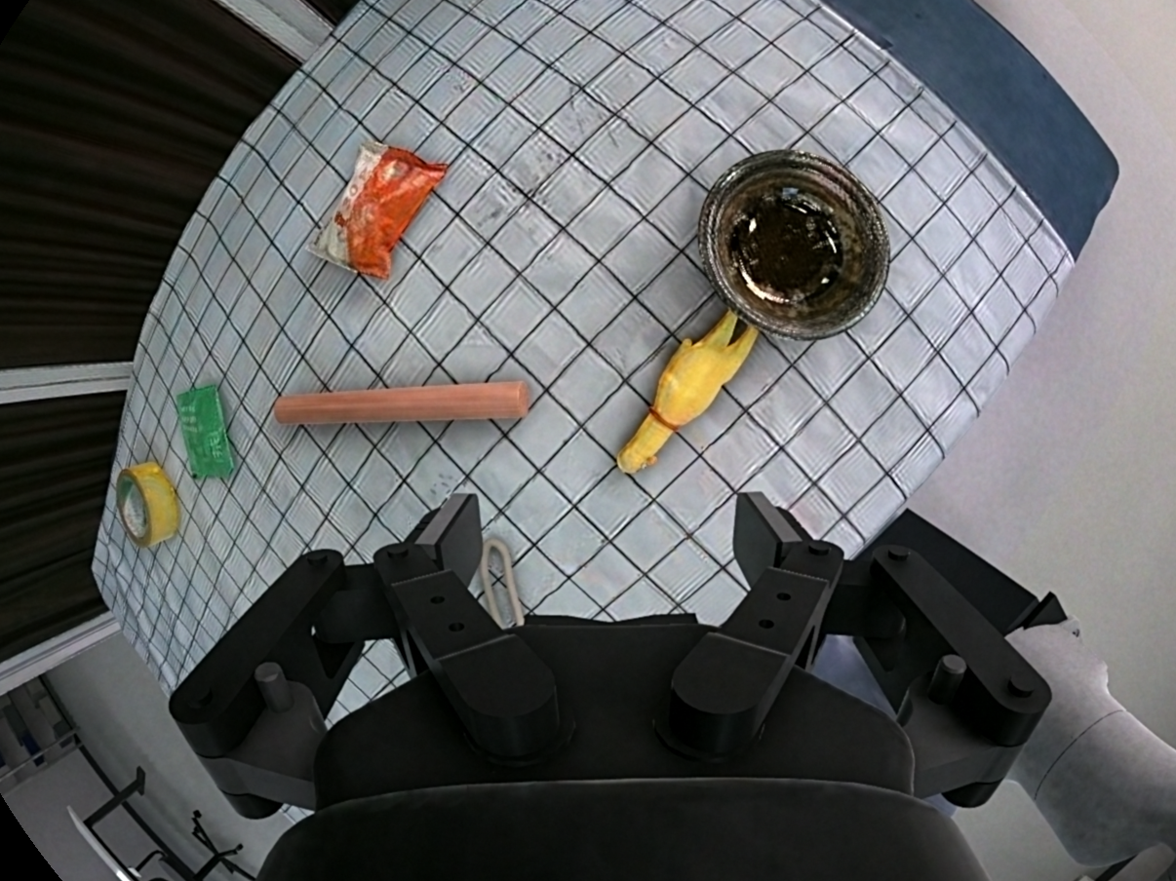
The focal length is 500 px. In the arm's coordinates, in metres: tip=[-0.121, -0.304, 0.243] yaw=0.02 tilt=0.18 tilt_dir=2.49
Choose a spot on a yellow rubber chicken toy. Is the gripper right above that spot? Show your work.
Yellow rubber chicken toy: at (679, 385)
Where the gripper would land: (645, 432)
Offset right in the picture ≈ 0.023 m
Offset up in the picture ≈ 0.033 m
Picture right, in the arm's axes = (cos(yaw), sin(yaw)) = (cos(0.02), sin(0.02)) = (1.000, 0.020)
Picture up, in the arm's axes = (-sin(yaw), cos(yaw)) = (-0.020, 1.000)
Move = offset right * picture right + offset up * picture up = 0.023 * (1.000, 0.020) + 0.033 * (-0.020, 1.000) = (0.022, 0.033) m
Goal = tip + move = (-0.121, -0.304) + (0.022, 0.033) = (-0.099, -0.271) m
Length of the move = sqrt(0.022^2 + 0.033^2) = 0.040 m
Lined up (within 0.02 m)? 0.040 >= 0.02, so no
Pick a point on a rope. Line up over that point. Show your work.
Rope: at (504, 550)
Where the gripper would land: (645, 432)
Offset right in the picture ≈ -0.111 m
Offset up in the picture ≈ -0.099 m
Picture right, in the arm's axes = (cos(yaw), sin(yaw)) = (cos(0.02), sin(0.02)) = (1.000, 0.020)
Picture up, in the arm's axes = (-sin(yaw), cos(yaw)) = (-0.020, 1.000)
Move = offset right * picture right + offset up * picture up = -0.111 * (1.000, 0.020) + (-0.099) * (-0.020, 1.000) = (-0.109, -0.101) m
Goal = tip + move = (-0.121, -0.304) + (-0.109, -0.101) = (-0.230, -0.405) m
Length of the move = sqrt((-0.109)^2 + (-0.101)^2) = 0.149 m
Lined up before moving (within 0.02 m)? 0.149 >= 0.02, so no
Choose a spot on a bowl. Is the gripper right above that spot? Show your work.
Bowl: at (789, 247)
Where the gripper would land: (645, 432)
Offset right in the picture ≈ 0.104 m
Offset up in the picture ≈ 0.135 m
Picture right, in the arm's axes = (cos(yaw), sin(yaw)) = (cos(0.02), sin(0.02)) = (1.000, 0.020)
Picture up, in the arm's axes = (-sin(yaw), cos(yaw)) = (-0.020, 1.000)
Move = offset right * picture right + offset up * picture up = 0.104 * (1.000, 0.020) + 0.135 * (-0.020, 1.000) = (0.101, 0.137) m
Goal = tip + move = (-0.121, -0.304) + (0.101, 0.137) = (-0.020, -0.167) m
Length of the move = sqrt(0.101^2 + 0.137^2) = 0.170 m
Lined up (within 0.02 m)? 0.170 >= 0.02, so no
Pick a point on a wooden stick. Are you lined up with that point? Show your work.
Wooden stick: at (305, 407)
Where the gripper would land: (645, 432)
Offset right in the picture ≈ -0.285 m
Offset up in the picture ≈ 0.015 m
Picture right, in the arm's axes = (cos(yaw), sin(yaw)) = (cos(0.02), sin(0.02)) = (1.000, 0.020)
Picture up, in the arm's axes = (-sin(yaw), cos(yaw)) = (-0.020, 1.000)
Move = offset right * picture right + offset up * picture up = -0.285 * (1.000, 0.020) + 0.015 * (-0.020, 1.000) = (-0.285, 0.009) m
Goal = tip + move = (-0.121, -0.304) + (-0.285, 0.009) = (-0.406, -0.295) m
Length of the move = sqrt((-0.285)^2 + 0.009^2) = 0.285 m
Lined up (within 0.02 m)? 0.285 >= 0.02, so no
